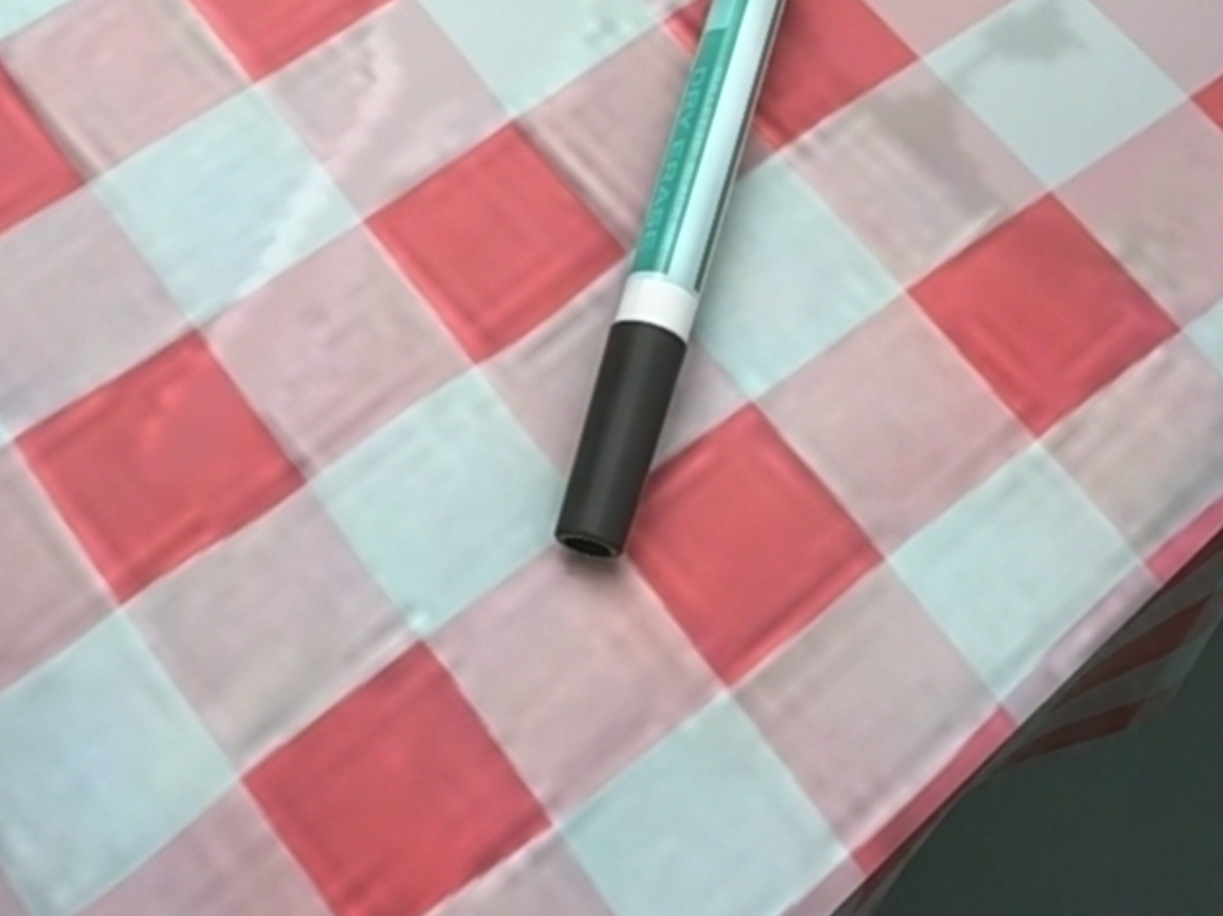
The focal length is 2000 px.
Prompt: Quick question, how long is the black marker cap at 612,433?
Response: approx. 0.046m

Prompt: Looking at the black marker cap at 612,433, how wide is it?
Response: approx. 0.015m

